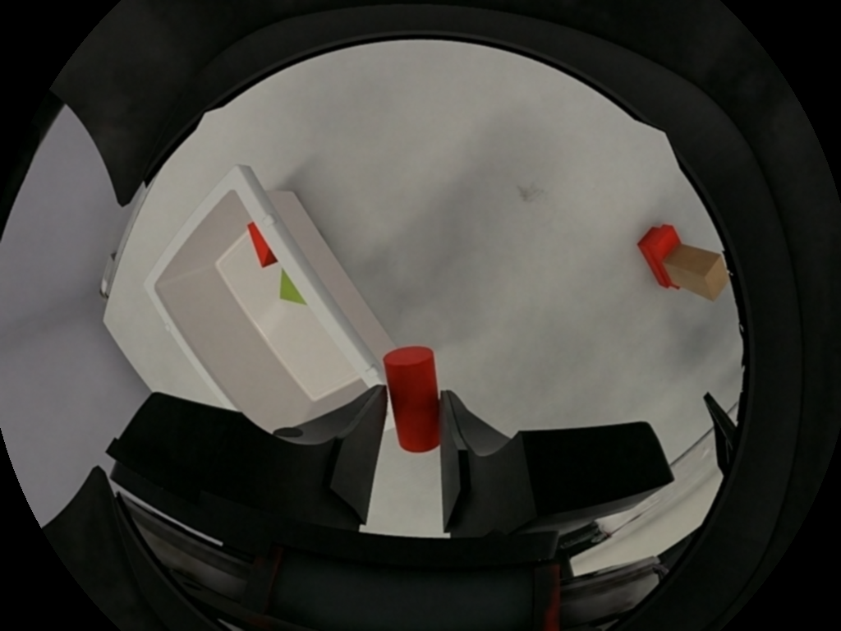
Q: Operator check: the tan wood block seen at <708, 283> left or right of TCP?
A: right
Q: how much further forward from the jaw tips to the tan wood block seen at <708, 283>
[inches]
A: 1.7
